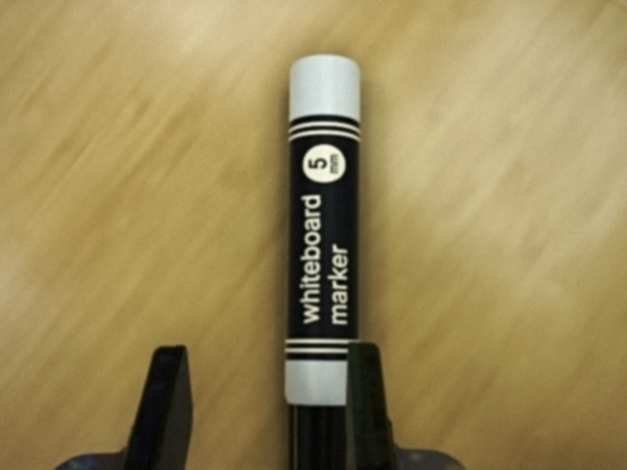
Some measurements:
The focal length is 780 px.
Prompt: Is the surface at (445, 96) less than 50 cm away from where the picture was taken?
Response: yes

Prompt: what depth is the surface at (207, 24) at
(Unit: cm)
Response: 22.2

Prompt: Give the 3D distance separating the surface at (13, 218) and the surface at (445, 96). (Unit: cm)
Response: 12.4

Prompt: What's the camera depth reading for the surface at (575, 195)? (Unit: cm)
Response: 21.2

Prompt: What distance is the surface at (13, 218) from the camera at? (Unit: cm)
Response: 21.4

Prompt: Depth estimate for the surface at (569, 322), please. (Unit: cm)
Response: 20.7

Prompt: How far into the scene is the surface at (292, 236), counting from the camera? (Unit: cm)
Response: 19.7

